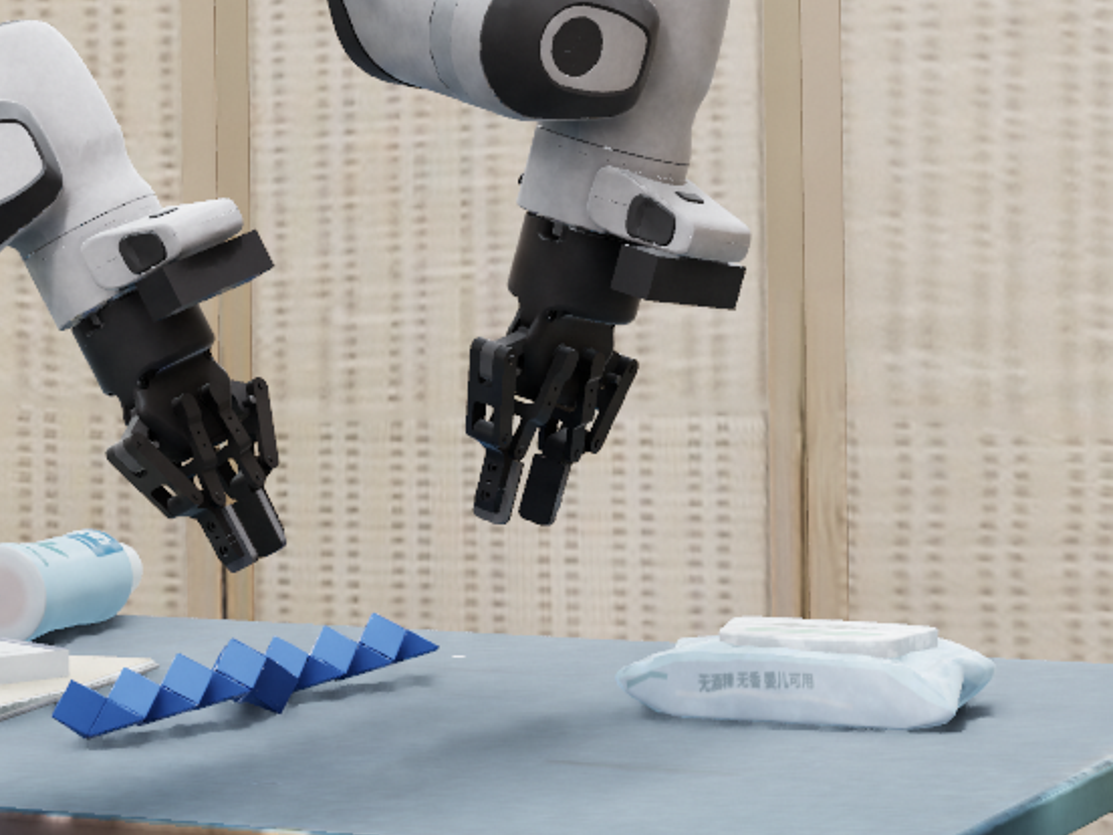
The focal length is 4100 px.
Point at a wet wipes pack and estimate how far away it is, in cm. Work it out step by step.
Location: (900, 686)
Edges: (637, 661), (987, 682)
Apparent size = √((987 − 637)² + (682 − 661)²) = 351 px
Physical size ≈ 19.7 cm
Distance = focal length × physical size / apparent size = 4100 × 19.7 / 351 = 230.1 cm
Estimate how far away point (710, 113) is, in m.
2.98
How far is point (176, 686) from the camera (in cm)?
228.3
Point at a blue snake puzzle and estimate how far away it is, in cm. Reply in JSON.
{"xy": [156, 702], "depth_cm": 227.7}
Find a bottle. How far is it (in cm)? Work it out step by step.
Location: (11, 604)
Edges: (37, 542), (52, 629)
Apparent size = √((52 − 37)² + (629 − 542)²) = 88 px
Physical size ≈ 5.8 cm
Distance = focal length × physical size / apparent size = 4100 × 5.8 / 88 = 270.2 cm
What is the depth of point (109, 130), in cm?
242.1
